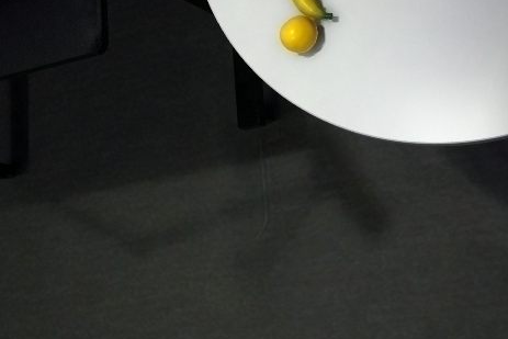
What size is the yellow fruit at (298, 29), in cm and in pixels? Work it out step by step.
True size ≈ 6.0 cm
Opposite edges: (298, 15), (298, 52)
Size in the image = 52 - 15 = 37 px
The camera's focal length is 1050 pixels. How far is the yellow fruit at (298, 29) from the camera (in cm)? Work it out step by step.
Depth = focal length * true size / size in the image = 1050 * 6.0 / 37 = 170.3 cm
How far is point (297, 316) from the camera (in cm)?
244.7
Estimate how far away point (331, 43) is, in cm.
171.0
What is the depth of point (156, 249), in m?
2.669
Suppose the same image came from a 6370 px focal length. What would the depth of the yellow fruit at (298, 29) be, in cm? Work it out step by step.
Depth = focal length * true size / size in the image = 6370 * 6.0 / 37 = 1033.0 cm
